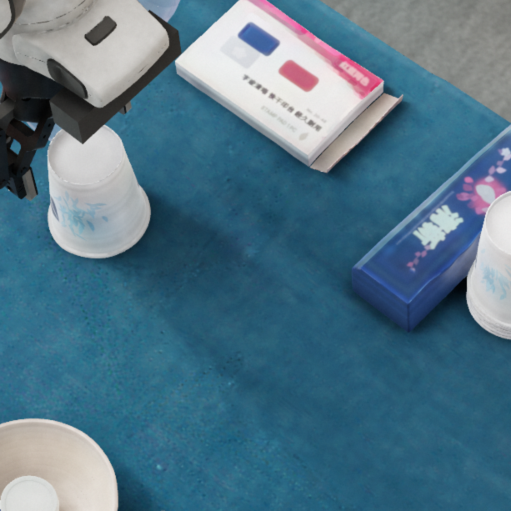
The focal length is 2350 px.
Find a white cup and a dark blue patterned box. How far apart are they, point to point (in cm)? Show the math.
White cup: pixel (82, 202), depth ~ 163.3 cm
Dark blue patterned box: pixel (411, 255), depth ~ 163.0 cm
Difference in the image plane ~ 23.2 cm
Depth difference = 163.3 - 163.0 = 0.3 cm
Total distance = sqrt(difference in the image plane**2 + depth difference**2) = sqrt(23.2**2 + 0.3**2) = 23.2 cm
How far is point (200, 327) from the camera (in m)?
1.655
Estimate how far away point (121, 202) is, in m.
1.650
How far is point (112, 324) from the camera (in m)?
1.658
